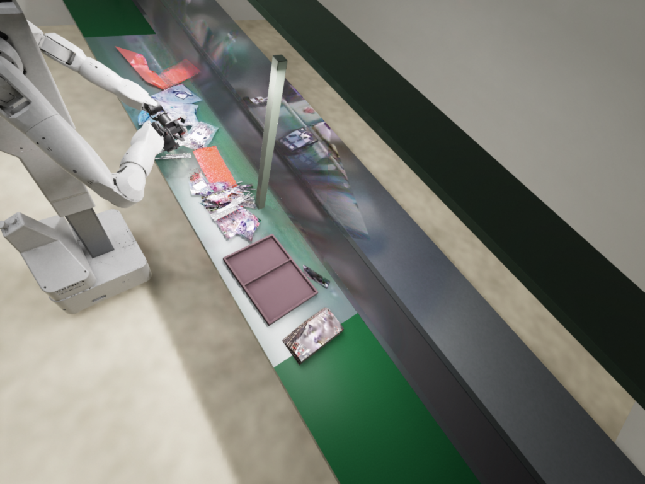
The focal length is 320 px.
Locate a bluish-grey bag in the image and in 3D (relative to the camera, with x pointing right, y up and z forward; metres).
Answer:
(165,96), at (-1.033, 0.959, 2.094)

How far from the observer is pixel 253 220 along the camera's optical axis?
1.715m

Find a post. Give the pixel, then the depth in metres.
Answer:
(274, 105), 1.259 metres

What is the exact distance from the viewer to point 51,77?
1091 millimetres

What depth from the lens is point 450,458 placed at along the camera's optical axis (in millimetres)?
1320

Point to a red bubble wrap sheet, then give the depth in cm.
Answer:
(216,163), 188.3 cm

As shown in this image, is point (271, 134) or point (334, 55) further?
point (271, 134)

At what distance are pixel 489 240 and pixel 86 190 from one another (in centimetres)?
169.8

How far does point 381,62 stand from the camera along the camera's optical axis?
1.241 meters

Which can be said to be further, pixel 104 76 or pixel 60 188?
pixel 104 76

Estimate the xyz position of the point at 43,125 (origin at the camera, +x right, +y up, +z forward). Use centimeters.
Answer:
(-82.9, 34.8, 94.7)

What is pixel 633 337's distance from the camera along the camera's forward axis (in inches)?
30.25

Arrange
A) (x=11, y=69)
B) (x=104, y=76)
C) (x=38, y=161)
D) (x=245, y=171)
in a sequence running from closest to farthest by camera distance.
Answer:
1. (x=11, y=69)
2. (x=38, y=161)
3. (x=104, y=76)
4. (x=245, y=171)

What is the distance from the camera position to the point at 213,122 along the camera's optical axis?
2.078m

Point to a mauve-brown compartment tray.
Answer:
(263, 283)

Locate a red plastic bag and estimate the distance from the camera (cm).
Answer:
[154, 79], 213.1 cm

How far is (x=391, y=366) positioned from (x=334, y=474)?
0.489 meters

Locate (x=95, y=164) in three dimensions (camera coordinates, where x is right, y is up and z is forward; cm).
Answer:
(-74.5, 25.5, 104.4)

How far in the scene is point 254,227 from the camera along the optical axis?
168.9 cm

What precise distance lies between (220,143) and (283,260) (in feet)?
2.977

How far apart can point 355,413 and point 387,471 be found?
0.230 meters

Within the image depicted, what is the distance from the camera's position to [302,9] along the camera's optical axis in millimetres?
1329
